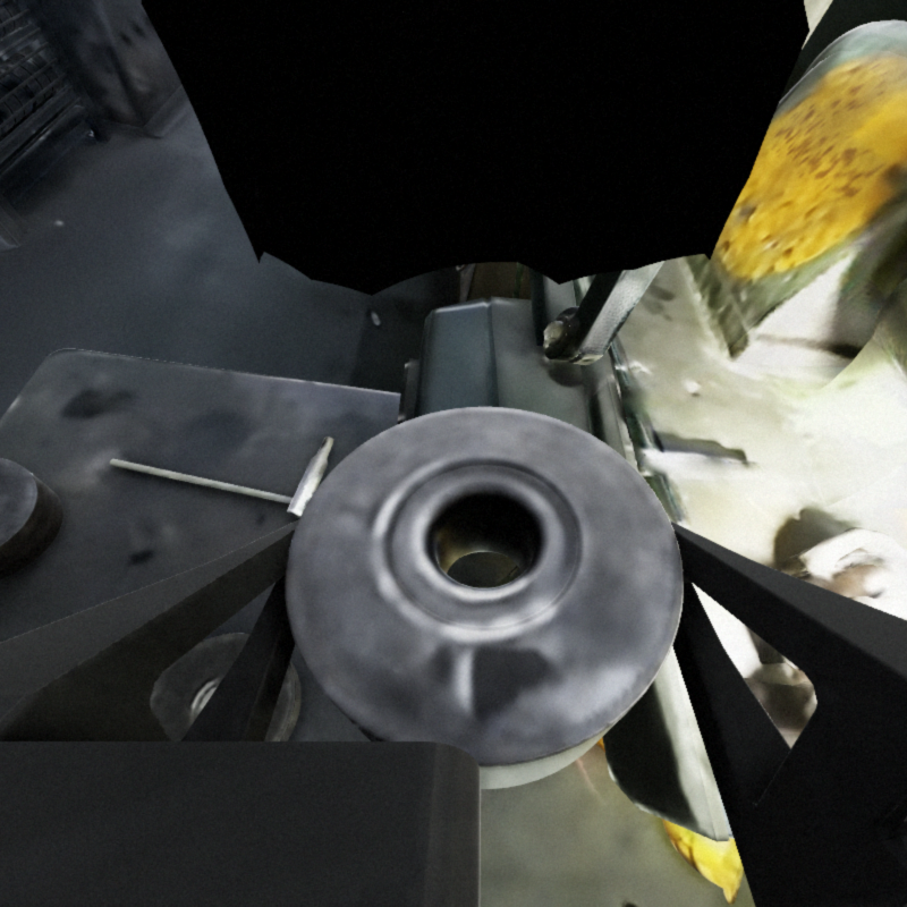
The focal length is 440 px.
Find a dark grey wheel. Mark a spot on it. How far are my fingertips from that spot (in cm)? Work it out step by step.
Where the fingertips would meet: pixel (483, 538), depth ≈ 12.7 cm
Dark grey wheel: pixel (401, 503), depth ≈ 11.8 cm
Ahead = object depth - fingertip depth = 11.8 - 12.7 = -0.9 cm
Right of the fingertips ≈ -2.2 cm
Down from the fingertips ≈ -1.1 cm
Distance = sqrt(ahead^2 + right^2 + down^2) = sqrt((-0.9)^2 + (-2.2)^2 + (-1.1)^2) = 2.6 cm
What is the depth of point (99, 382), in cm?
45.9
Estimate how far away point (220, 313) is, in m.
1.26
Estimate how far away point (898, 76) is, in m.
0.31
